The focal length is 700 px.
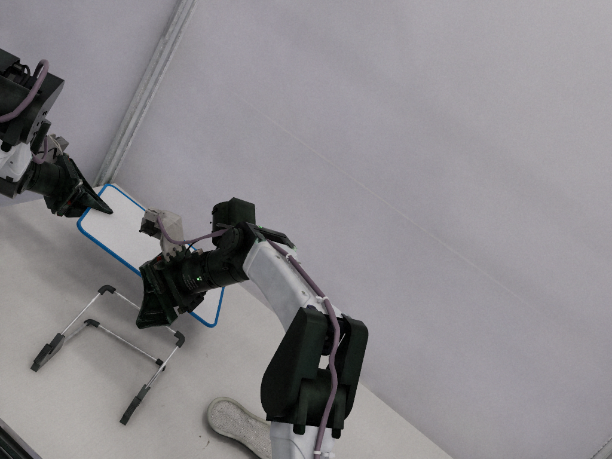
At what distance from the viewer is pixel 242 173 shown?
61.18 inches

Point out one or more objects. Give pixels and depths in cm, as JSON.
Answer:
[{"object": "whiteboard stand", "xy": [53, 348], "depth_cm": 106.6}]

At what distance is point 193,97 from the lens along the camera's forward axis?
156.8cm

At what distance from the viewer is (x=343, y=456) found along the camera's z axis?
4.129ft

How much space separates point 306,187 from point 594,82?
0.599 m

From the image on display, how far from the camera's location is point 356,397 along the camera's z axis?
1441mm

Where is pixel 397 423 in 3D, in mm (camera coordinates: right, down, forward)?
(189, 401, 1439)

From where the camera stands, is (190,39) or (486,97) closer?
(486,97)

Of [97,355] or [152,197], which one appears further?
[152,197]

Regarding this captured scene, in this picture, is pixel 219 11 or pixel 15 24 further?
pixel 219 11

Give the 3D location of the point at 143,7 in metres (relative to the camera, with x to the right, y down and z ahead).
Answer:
(-0.333, -0.456, 1.427)

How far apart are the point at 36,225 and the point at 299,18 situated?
672mm

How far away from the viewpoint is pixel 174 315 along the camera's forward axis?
41.40 inches

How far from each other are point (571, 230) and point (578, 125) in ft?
0.635

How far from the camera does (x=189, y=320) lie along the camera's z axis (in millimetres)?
1360

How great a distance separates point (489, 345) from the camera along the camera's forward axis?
4.597 feet

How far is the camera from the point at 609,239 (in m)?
1.276

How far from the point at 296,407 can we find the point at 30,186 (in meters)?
0.652
